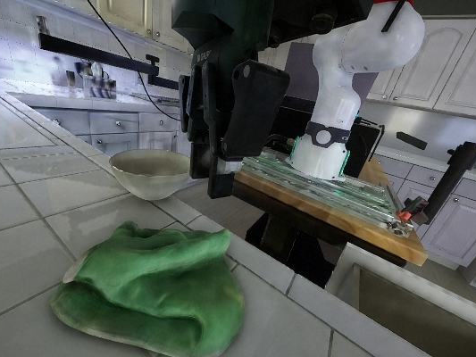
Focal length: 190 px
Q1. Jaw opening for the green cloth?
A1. 106 mm

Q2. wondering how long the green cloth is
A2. 154 mm

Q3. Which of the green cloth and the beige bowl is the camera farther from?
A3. the beige bowl

